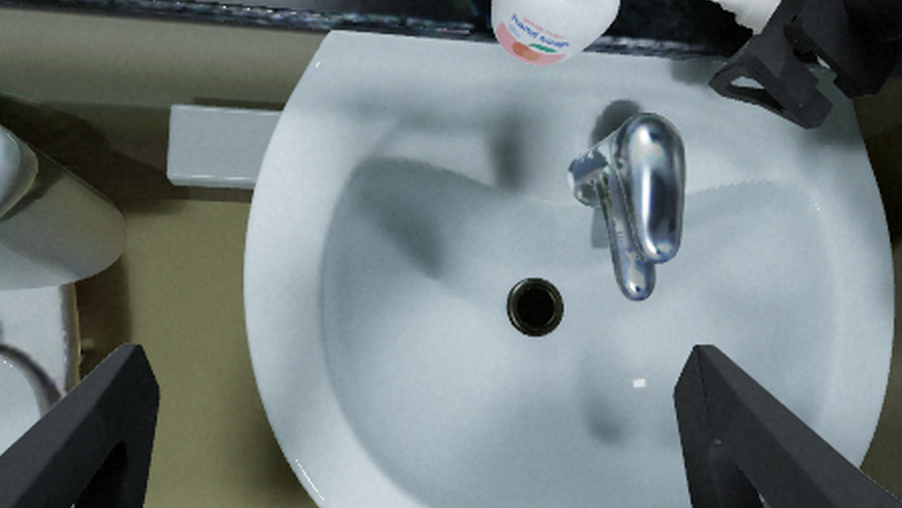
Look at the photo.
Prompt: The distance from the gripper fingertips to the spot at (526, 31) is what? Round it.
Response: Distance is 0.42 m.

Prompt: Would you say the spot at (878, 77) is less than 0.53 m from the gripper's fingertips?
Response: yep

